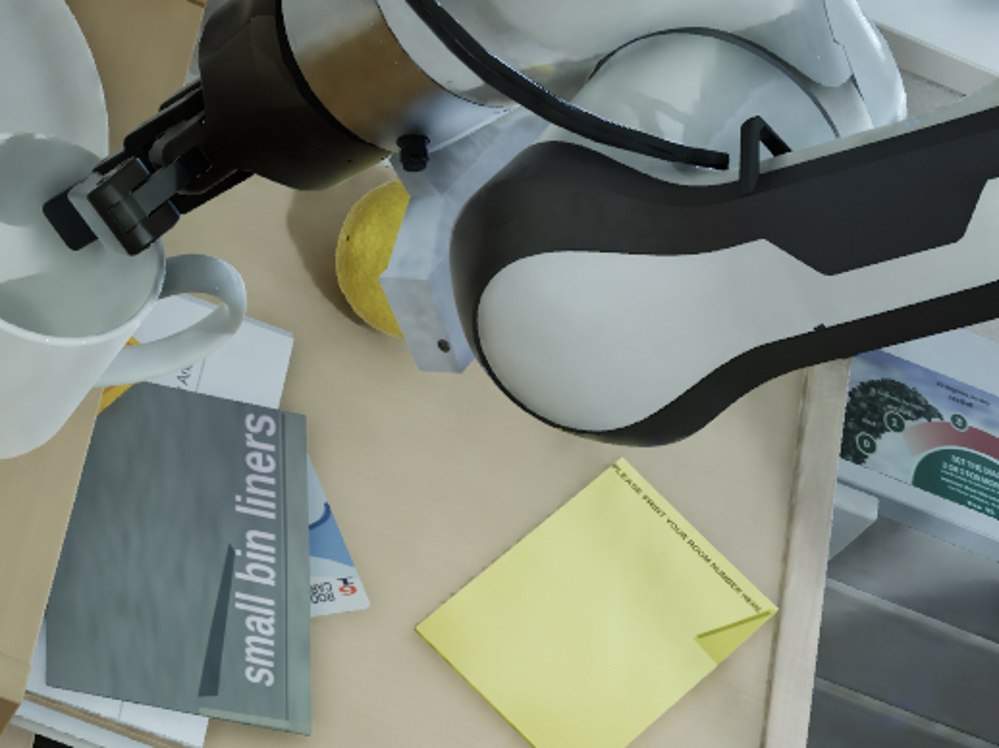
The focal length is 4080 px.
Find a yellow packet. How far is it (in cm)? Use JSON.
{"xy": [579, 679], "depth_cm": 166.5}
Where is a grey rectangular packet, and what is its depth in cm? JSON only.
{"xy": [213, 592], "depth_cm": 161.5}
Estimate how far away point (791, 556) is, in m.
1.743
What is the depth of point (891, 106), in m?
1.305
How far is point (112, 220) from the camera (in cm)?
140.5
